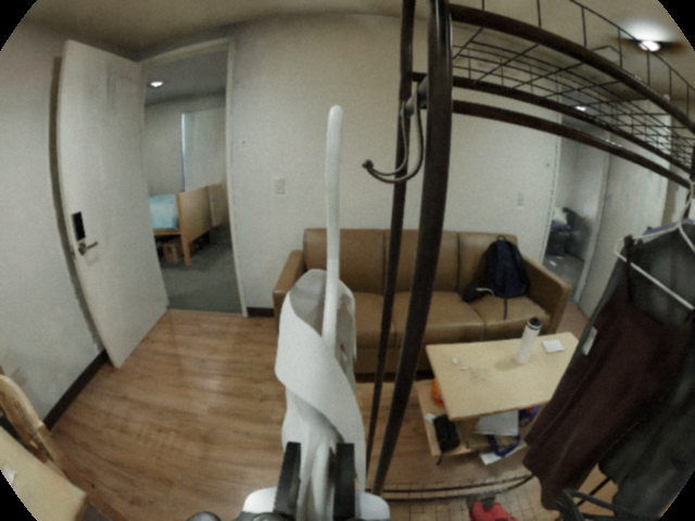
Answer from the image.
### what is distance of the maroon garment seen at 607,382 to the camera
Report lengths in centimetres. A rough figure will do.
About 42 centimetres

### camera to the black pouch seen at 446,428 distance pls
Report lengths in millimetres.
About 1139 millimetres

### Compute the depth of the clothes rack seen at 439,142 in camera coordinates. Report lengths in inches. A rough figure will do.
About 7 inches

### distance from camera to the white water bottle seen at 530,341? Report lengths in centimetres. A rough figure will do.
About 113 centimetres

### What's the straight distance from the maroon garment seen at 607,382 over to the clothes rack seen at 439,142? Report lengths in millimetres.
About 725 millimetres

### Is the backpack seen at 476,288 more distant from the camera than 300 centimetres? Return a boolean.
False

